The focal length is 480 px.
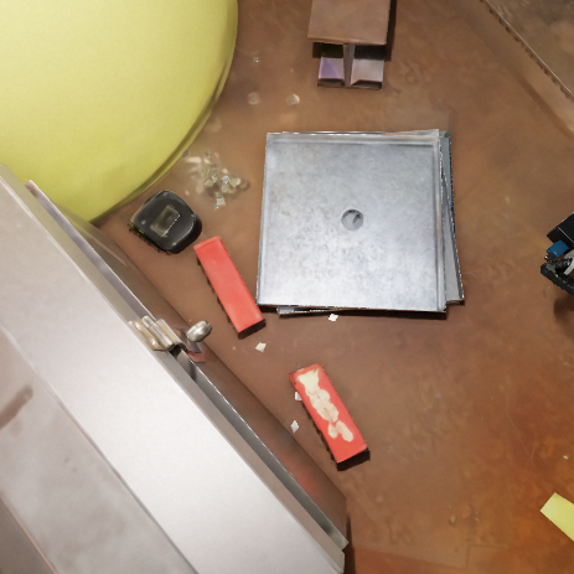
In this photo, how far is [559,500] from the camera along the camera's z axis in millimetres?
557

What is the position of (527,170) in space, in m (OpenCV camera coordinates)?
(0.332, -0.161, 0.646)

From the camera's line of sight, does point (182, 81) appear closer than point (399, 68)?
Yes

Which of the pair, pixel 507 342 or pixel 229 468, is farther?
pixel 507 342

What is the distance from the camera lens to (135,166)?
2.081ft

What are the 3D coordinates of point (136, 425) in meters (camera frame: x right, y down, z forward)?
(-0.108, 0.101, 0.354)

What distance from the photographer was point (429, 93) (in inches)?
26.82

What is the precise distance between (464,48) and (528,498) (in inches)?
24.28

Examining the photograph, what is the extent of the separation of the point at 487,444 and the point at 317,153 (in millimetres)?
431

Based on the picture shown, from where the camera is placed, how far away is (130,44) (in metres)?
0.494

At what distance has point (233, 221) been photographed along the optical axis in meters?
0.667

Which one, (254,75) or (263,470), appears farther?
(254,75)

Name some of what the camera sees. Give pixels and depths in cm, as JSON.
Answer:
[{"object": "silver metal plate", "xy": [329, 254], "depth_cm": 61.5}, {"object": "plain red box", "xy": [221, 283], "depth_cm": 61.1}, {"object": "black tape measure", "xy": [182, 225], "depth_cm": 64.1}]

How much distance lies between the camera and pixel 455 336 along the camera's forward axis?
0.609 meters

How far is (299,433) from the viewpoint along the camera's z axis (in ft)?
1.974

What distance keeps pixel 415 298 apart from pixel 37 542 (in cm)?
45.0

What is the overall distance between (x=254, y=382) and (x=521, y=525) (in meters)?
0.364

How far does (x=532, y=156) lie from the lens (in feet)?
2.130
